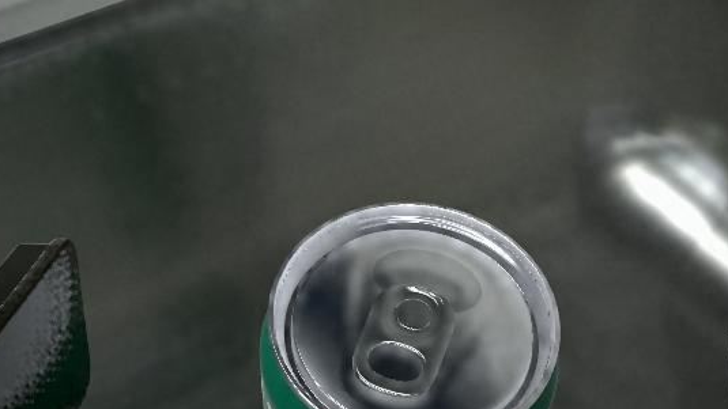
The spot at (274,406) has a depth from the camera of 18 cm.
In this photo, of the spot at (698,218) and the spot at (71,87), the more distant one is the spot at (698,218).
The depth gap between the spot at (433,15) and the farther spot at (651,237) is 6 cm.
The camera sees the spot at (33,294) at a depth of 11 cm.
The distance between the lens and the spot at (219,148) is 24 cm.
A string stretched from the spot at (698,218) to the spot at (433,15) would measure 12 cm.
